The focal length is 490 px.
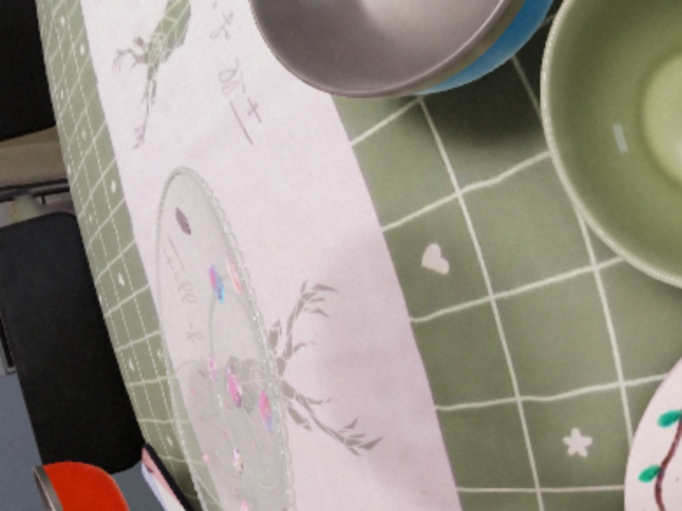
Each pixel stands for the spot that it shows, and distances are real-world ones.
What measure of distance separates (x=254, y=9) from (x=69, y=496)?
0.374 metres

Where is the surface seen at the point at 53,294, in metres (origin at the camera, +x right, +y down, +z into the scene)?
(-0.424, 0.054, 0.639)

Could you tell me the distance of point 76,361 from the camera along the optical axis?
63.7 cm

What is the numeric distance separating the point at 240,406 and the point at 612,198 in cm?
13.7

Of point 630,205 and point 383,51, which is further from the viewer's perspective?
point 383,51

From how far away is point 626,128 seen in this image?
0.472 feet

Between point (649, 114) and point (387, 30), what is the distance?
0.107 m

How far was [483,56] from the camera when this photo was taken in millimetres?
133

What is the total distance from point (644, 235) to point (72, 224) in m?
0.722

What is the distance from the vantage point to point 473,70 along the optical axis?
0.141 meters

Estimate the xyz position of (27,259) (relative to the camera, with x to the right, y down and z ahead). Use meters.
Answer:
(-0.462, 0.000, 0.624)

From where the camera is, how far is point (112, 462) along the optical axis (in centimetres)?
61.0

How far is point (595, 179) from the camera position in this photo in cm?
13.9

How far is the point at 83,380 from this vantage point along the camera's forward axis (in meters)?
0.634

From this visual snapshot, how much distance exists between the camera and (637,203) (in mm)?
138
